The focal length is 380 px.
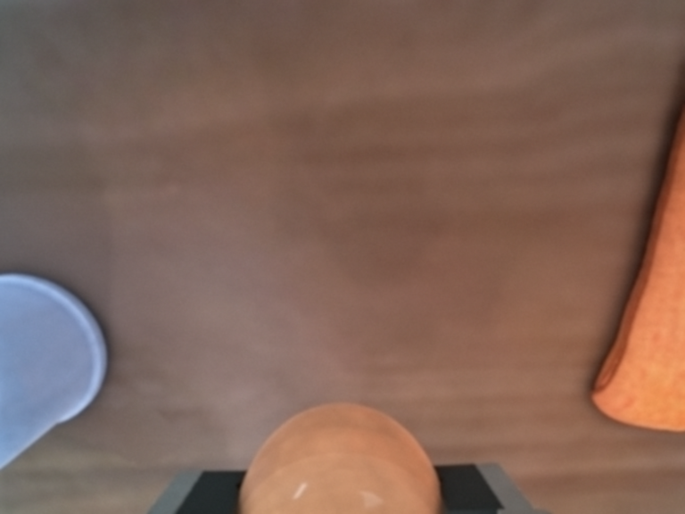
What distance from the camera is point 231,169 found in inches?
4.54

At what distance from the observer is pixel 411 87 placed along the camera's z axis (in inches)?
4.38

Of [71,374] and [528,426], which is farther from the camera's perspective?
[528,426]

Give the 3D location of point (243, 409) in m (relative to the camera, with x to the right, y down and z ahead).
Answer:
(-0.034, 0.052, 0.130)

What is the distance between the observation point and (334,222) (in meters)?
0.119

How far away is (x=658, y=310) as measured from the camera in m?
0.114

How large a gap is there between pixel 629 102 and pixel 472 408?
0.350ft

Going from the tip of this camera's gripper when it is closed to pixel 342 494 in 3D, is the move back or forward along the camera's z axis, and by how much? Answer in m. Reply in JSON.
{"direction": "back", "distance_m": 0.021}

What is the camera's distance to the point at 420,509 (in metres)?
0.062

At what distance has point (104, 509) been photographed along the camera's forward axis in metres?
0.138

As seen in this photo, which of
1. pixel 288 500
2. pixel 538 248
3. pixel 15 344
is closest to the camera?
pixel 288 500

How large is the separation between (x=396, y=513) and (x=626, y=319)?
10.3cm

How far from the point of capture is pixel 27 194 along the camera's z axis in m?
0.117

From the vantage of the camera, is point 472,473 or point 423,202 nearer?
point 472,473

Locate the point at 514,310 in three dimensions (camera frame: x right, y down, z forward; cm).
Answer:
(5.6, 1.7, 12.4)

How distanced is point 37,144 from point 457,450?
167 mm

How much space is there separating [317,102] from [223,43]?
31mm

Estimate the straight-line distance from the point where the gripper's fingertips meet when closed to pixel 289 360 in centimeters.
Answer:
5.2

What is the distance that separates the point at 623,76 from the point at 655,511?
15.1 cm

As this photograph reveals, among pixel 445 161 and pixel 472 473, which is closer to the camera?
pixel 472 473

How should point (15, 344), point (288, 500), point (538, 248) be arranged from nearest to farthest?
point (288, 500), point (15, 344), point (538, 248)

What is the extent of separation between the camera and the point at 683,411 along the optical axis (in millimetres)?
119

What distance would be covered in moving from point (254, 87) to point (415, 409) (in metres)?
0.115

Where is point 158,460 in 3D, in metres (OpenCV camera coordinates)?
(-0.065, 0.072, 0.134)

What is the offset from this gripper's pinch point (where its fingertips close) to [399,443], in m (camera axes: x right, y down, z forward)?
(0.011, -0.018, -0.012)

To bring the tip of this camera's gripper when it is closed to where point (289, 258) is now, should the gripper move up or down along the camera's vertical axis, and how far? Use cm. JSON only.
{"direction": "up", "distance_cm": 5.1}

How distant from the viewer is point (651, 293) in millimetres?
115
